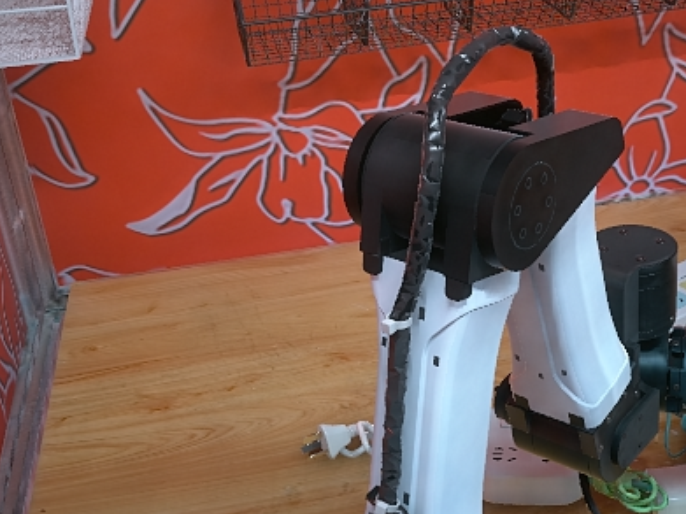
Which one's further back, the surface at x=532, y=439 or the surface at x=548, y=62?
Answer:
surface at x=532, y=439
Measure the straight-line distance from the surface at x=369, y=246 to the surface at x=532, y=439. Give it in centimeters.
Answer:
23.8
closer to camera: the surface at x=200, y=58 or the surface at x=369, y=246?
Answer:
surface at x=369, y=246
How far is the surface at x=255, y=181 beyond the surface at x=265, y=507 as seen from the camera (centimeters)?
Answer:
39.7
I need the actual distance from the surface at x=200, y=58 to the surface at x=548, y=62, not the on-screen one. Give it in centimeters.
Answer:
73.5
The surface at x=116, y=102: more than 300 centimeters from the lens or not? Return a boolean.
Answer:
false
